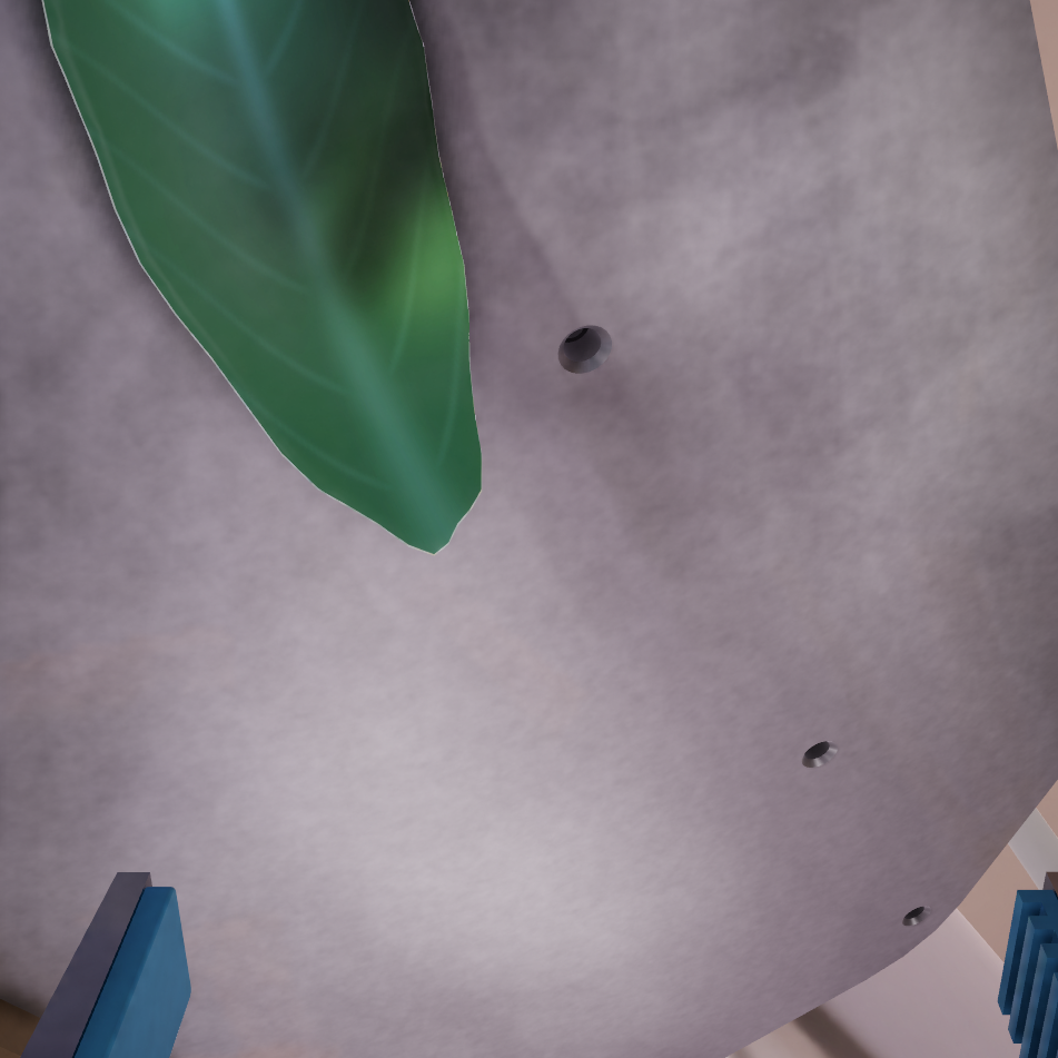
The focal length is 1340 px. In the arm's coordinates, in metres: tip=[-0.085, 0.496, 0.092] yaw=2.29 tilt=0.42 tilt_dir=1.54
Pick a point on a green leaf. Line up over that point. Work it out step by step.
Green leaf: pixel (237, 148)
Spot straight below the gripper: (346, 280)
Error right in the image: about -0.016 m
Error up in the image: about 0.024 m
Image right, in the arm's axes = (cos(yaw), sin(yaw)) = (cos(2.29), sin(2.29)) = (-0.659, 0.752)
Image up, in the arm's axes = (-sin(yaw), cos(yaw)) = (-0.752, -0.659)
Move = error right * image right + error up * image up = -0.016 * (-0.659, 0.752) + 0.024 * (-0.752, -0.659) = (-0.008, -0.028) m
Target = tip + move = (-0.085, 0.496) + (-0.008, -0.028) = (-0.093, 0.468) m
Distance to move = sqrt((-0.008)^2 + (-0.028)^2) = 0.029 m
Lined up to begin with (within 0.02 m)? 0.029 >= 0.02, so no
